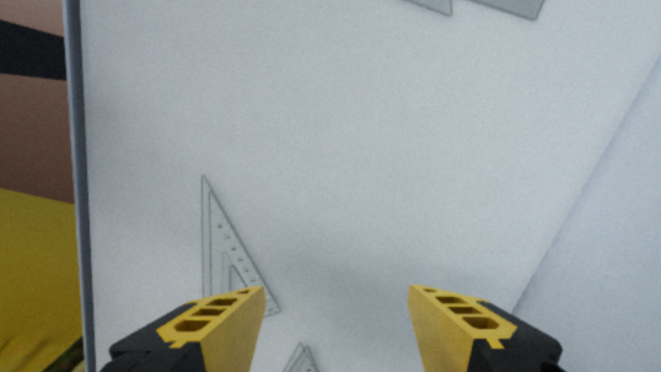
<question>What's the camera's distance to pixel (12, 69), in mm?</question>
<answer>239 millimeters</answer>
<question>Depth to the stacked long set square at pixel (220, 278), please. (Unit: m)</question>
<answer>0.200 meters</answer>
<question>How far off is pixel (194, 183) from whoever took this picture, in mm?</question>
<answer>184 millimeters</answer>
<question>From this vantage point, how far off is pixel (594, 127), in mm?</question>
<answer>167 millimeters</answer>
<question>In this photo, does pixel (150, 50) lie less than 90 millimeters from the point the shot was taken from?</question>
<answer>no</answer>
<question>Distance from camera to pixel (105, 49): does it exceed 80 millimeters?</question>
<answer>yes</answer>
